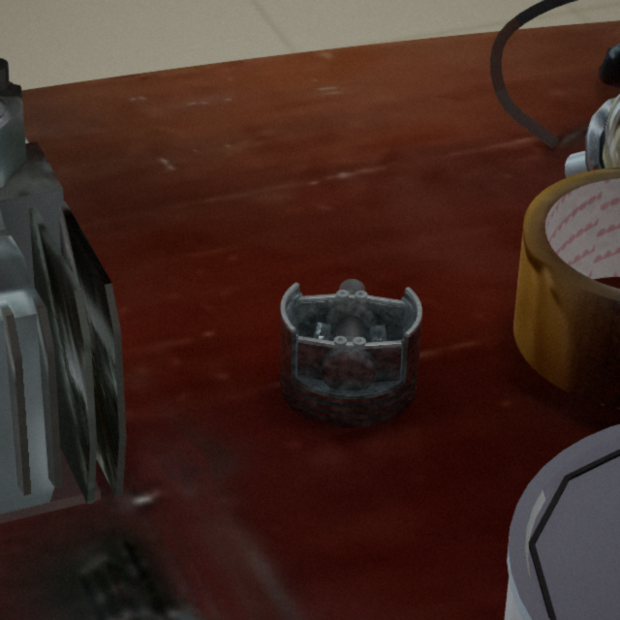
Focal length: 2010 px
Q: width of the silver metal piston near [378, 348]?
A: 49 mm.
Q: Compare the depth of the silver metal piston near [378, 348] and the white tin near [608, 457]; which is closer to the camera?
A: The white tin.
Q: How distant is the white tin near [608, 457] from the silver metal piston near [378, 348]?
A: 195 mm.
